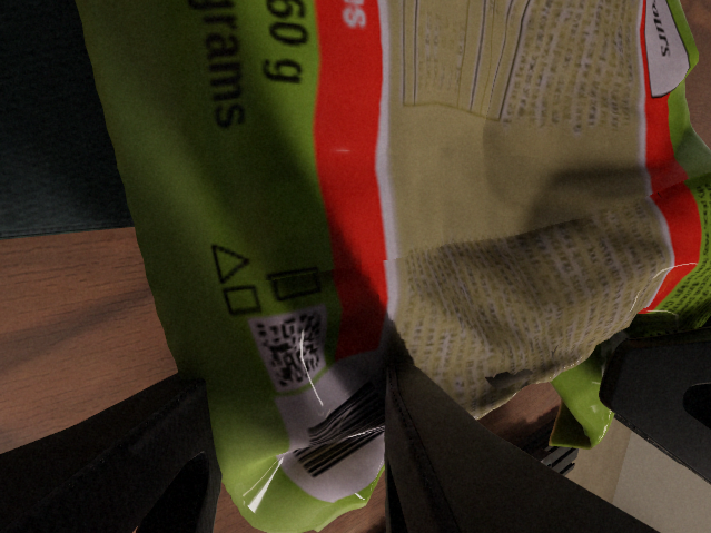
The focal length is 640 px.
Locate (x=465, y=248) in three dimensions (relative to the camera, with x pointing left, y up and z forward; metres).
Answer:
(-0.019, 0.003, 0.112)

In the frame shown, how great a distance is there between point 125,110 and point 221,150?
1.3 cm

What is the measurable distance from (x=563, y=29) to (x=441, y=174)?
0.04 metres

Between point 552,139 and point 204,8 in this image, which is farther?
point 552,139

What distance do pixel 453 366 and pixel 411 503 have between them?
44 millimetres

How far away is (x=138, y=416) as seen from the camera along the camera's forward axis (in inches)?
2.81

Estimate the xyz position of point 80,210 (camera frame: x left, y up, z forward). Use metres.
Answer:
(0.056, 0.011, 0.131)

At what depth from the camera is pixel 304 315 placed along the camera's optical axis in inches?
3.32

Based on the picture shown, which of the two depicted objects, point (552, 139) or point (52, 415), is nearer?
point (552, 139)

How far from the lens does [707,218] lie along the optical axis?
4.98 inches

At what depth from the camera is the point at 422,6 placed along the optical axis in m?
0.09

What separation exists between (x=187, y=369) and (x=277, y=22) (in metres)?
0.05

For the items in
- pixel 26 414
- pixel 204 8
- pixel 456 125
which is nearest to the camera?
pixel 204 8

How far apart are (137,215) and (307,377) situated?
0.03 metres

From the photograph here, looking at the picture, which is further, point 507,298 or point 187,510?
point 507,298

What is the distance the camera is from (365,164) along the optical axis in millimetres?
84

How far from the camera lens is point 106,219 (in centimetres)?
13.5

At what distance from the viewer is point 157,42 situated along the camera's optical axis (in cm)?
7.7

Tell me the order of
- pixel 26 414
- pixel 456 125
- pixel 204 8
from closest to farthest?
pixel 204 8, pixel 456 125, pixel 26 414

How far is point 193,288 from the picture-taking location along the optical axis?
0.09 m

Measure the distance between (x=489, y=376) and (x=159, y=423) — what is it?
5.7 cm

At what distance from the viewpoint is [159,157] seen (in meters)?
0.08

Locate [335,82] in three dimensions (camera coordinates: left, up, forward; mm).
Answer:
(2, 23, 79)
